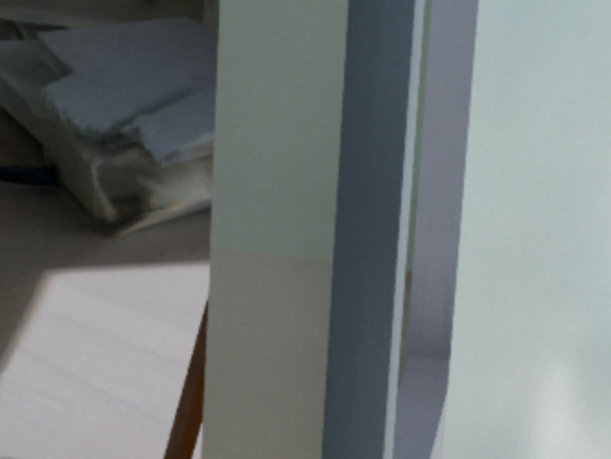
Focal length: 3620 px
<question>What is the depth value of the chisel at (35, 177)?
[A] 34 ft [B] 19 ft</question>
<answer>[B]</answer>
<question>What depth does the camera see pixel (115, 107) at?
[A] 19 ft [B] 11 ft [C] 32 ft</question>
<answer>[A]</answer>
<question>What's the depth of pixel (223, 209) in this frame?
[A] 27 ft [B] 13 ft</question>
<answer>[B]</answer>
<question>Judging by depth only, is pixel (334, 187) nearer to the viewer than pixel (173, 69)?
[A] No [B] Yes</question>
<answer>[B]</answer>
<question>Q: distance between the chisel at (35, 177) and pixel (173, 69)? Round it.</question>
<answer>1 ft</answer>
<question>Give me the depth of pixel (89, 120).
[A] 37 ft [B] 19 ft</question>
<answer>[B]</answer>
